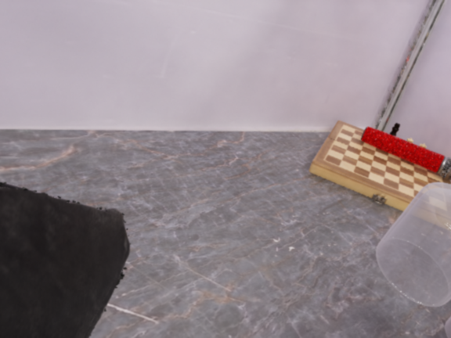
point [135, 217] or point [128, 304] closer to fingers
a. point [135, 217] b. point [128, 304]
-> b.
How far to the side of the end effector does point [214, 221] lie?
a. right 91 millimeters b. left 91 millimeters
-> b.
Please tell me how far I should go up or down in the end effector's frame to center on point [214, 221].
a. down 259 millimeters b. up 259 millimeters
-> a.
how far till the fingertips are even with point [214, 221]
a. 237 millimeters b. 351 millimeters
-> b.
